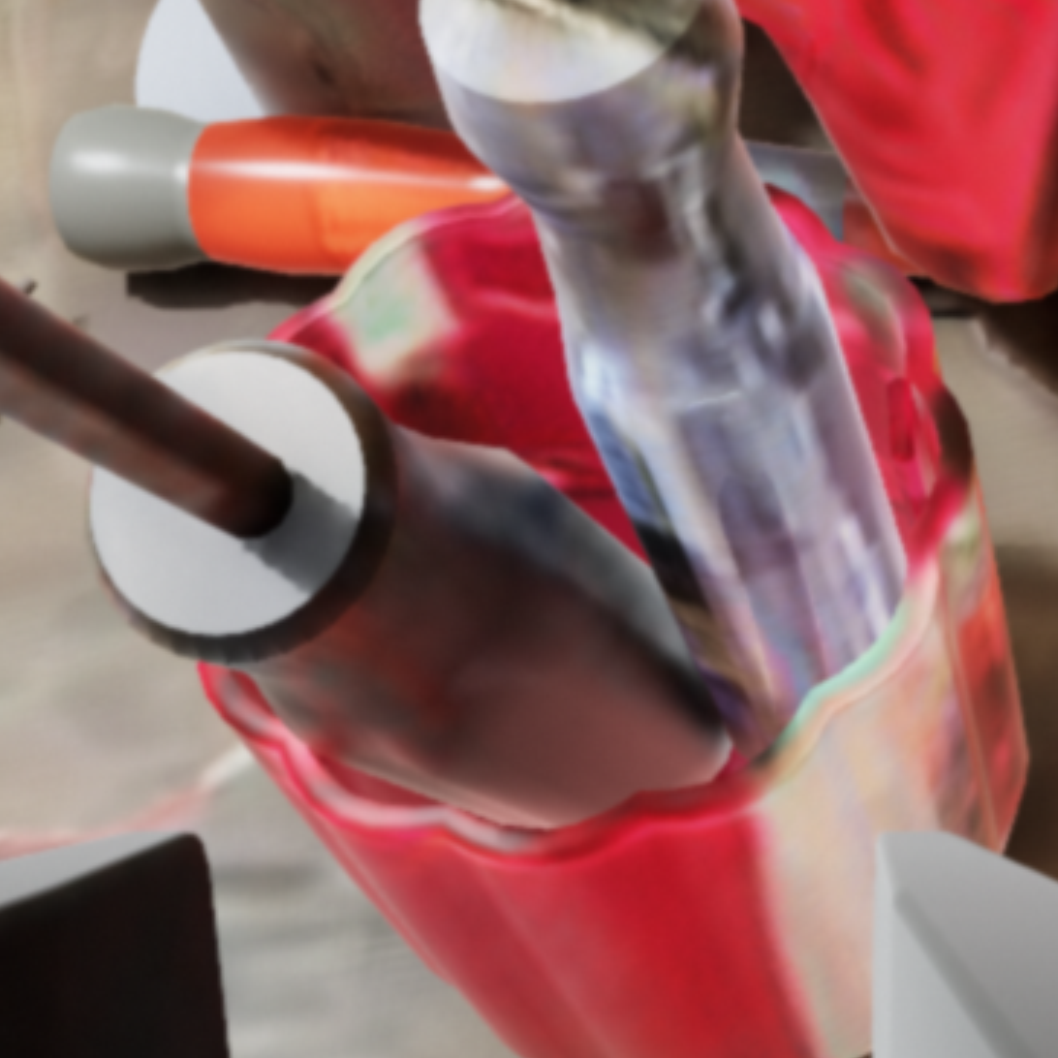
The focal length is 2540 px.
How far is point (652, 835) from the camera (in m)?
0.148
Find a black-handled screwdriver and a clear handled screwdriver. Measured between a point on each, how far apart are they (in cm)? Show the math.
Black-handled screwdriver: pixel (469, 635), depth ≈ 13.8 cm
Clear handled screwdriver: pixel (684, 318), depth ≈ 13.9 cm
Difference across the image ≈ 2.1 cm
Depth difference = 13.9 - 13.8 = 0.1 cm
Total distance = √(difference across the image² + depth difference²) = √(2.1² + 0.1²) = 2.1 cm
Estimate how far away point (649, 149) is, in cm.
12.5
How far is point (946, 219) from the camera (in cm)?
19.5
